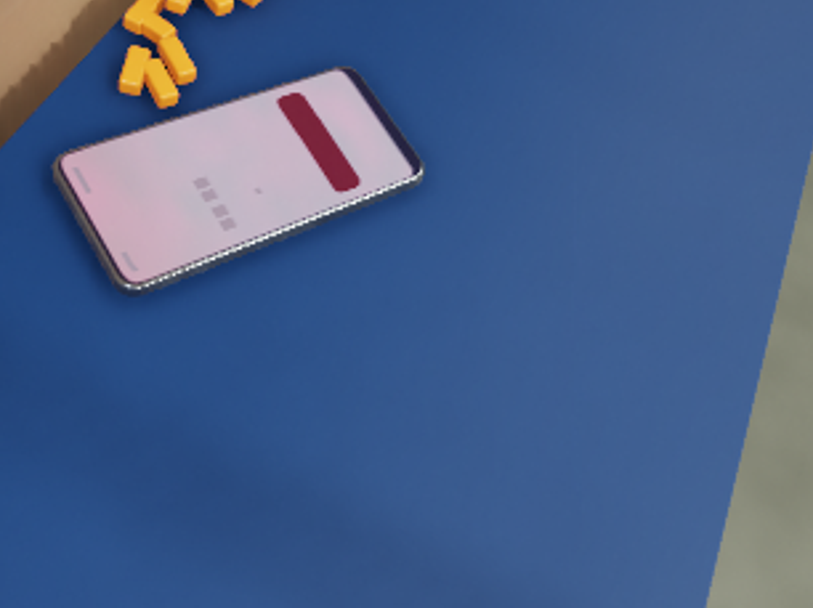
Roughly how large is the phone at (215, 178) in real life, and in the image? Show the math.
Actual span ≈ 15.7 cm
Edges: (82, 232), (387, 111)
Span in pixels = √((387 − 82)² + (232 − 111)²) = 328 px
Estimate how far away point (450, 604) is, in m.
0.401
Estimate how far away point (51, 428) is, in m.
0.393
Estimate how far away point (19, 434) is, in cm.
38.9
